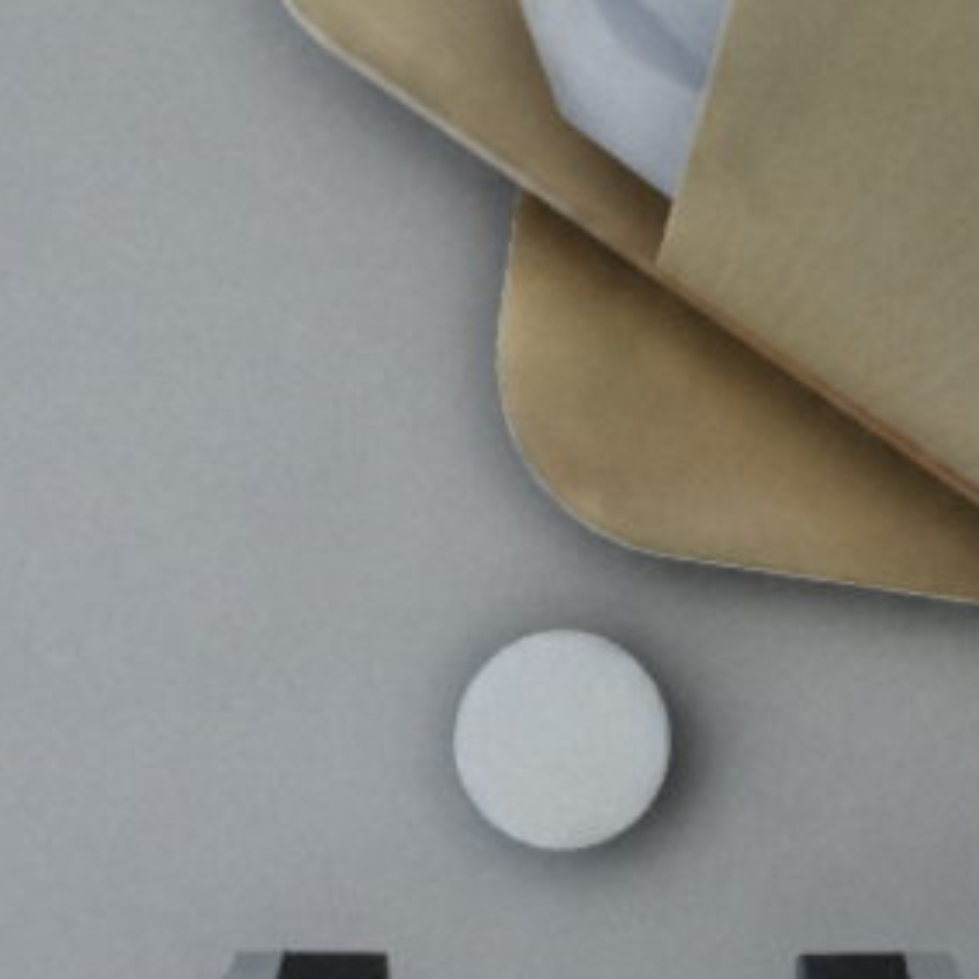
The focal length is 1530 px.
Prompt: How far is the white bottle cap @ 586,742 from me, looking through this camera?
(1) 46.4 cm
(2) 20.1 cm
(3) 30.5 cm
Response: (2)

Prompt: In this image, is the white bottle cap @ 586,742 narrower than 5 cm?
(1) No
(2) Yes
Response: (2)

